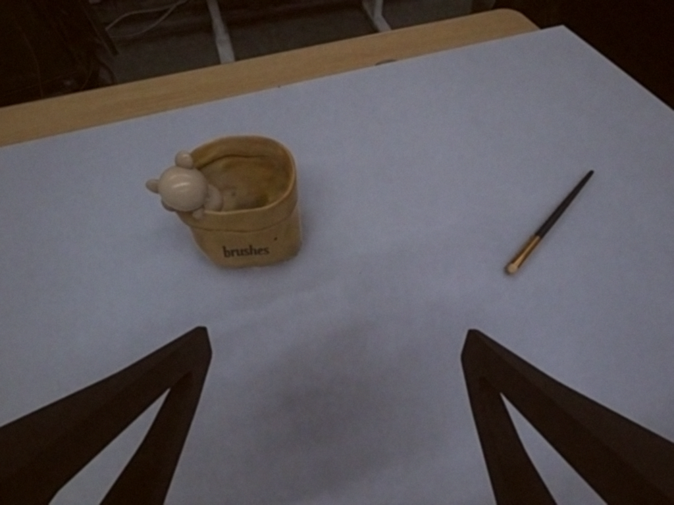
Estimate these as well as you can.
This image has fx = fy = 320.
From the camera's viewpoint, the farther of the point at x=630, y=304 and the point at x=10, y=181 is the point at x=10, y=181.
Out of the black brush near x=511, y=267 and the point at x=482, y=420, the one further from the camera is the black brush near x=511, y=267.
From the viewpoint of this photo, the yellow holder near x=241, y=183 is 10.3 in away.
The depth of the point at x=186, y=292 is 9.8 in.
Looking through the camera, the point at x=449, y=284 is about 10.0 in away.
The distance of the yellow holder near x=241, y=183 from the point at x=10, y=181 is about 9.0 in.
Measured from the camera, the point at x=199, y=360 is 4.1 in away.
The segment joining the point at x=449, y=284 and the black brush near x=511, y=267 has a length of 2.0 in.
